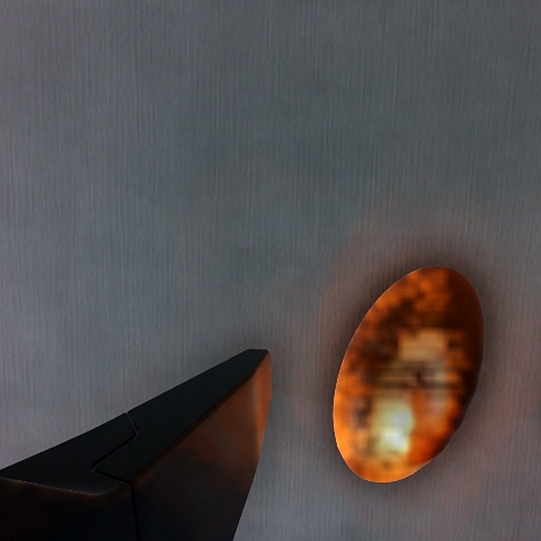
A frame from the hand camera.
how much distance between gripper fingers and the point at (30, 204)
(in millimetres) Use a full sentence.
The gap from the gripper tips to the point at (30, 204) is around 92 mm.
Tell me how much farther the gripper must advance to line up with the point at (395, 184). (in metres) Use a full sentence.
In the gripper's forward direction, the gap from the tips to the point at (395, 184) measures 0.026 m.
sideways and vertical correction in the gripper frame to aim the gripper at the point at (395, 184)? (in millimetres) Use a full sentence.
To line the gripper up with the point at (395, 184) in its own frame, it should move 4 mm left and 33 mm up.
